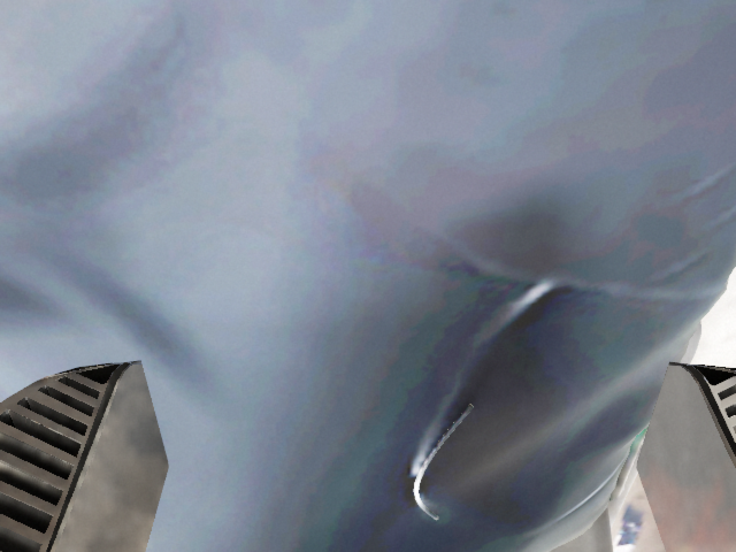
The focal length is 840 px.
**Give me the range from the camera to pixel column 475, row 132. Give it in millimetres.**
154 millimetres

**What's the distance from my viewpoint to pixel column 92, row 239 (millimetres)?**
157 millimetres

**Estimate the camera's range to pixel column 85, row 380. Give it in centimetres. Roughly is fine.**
10 centimetres

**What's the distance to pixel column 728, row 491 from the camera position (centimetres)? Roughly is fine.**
10 centimetres

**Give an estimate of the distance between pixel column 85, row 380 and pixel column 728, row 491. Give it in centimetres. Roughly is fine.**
8 centimetres

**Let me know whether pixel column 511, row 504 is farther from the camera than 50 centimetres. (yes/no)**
No

